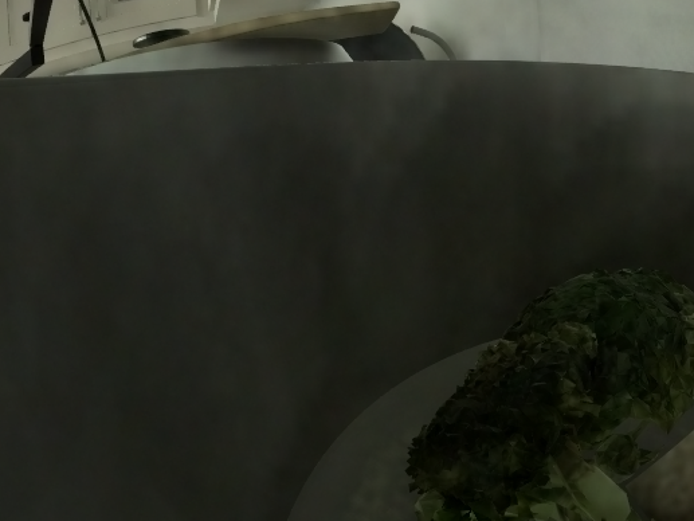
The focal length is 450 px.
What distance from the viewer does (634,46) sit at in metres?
0.32

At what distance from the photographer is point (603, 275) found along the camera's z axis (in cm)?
9.8

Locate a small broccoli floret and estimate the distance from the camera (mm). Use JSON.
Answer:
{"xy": [496, 414], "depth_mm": 67}

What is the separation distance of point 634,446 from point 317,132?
0.346ft

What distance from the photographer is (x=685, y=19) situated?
0.852ft

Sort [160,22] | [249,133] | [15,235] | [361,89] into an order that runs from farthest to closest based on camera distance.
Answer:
1. [160,22]
2. [361,89]
3. [249,133]
4. [15,235]

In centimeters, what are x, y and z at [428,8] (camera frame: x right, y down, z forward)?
(13.4, -43.7, 68.4)

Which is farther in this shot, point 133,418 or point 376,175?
point 376,175

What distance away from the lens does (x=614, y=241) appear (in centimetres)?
13.9

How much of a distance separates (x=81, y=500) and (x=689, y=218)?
17.5cm

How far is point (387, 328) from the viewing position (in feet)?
0.43

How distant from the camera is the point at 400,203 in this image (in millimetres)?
124

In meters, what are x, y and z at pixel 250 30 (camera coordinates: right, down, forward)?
(-0.038, -0.087, 0.153)

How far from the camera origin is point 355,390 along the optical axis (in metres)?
0.12

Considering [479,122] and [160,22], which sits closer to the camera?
[479,122]

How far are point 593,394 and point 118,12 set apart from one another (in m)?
1.74

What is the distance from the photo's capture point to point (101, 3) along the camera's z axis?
124.9 centimetres

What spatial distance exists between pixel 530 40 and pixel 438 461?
56.4 centimetres
